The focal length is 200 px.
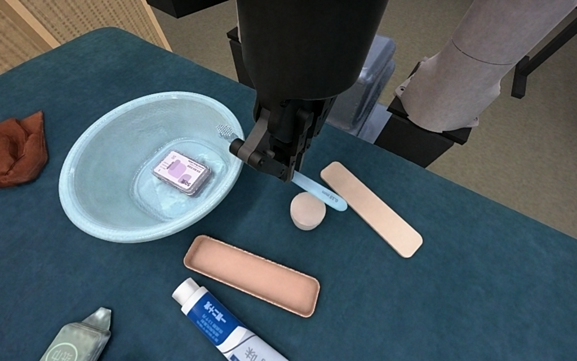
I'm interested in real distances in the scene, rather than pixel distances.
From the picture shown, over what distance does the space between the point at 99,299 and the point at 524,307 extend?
615 mm

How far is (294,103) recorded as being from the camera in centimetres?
12.9

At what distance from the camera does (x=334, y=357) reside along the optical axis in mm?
263

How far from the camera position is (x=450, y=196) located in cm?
36.9

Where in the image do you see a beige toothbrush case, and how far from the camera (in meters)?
[262, 271], 0.307 meters

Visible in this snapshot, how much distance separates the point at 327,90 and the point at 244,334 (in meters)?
0.296

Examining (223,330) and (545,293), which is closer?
(223,330)

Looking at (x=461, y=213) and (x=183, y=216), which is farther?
(x=461, y=213)

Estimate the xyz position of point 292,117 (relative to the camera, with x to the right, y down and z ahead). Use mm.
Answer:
(2, -43, 137)

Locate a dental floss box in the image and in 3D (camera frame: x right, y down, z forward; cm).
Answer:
(169, 169), at (-21.0, -1.9, 35.4)

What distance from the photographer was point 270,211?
0.352m

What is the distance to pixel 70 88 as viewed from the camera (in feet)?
1.598

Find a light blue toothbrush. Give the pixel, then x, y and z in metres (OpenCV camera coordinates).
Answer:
(329, 195), at (0.046, 0.017, 0.222)

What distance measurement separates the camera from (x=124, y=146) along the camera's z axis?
361mm

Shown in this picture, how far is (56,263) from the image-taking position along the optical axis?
0.311 metres

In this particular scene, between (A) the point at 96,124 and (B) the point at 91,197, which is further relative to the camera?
(A) the point at 96,124

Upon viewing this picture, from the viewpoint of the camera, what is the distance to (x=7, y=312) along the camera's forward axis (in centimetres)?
28.2

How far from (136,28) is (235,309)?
1423mm

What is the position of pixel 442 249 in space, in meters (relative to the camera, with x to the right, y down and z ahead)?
(0.250, 0.111, 0.327)

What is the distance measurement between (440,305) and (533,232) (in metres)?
0.220
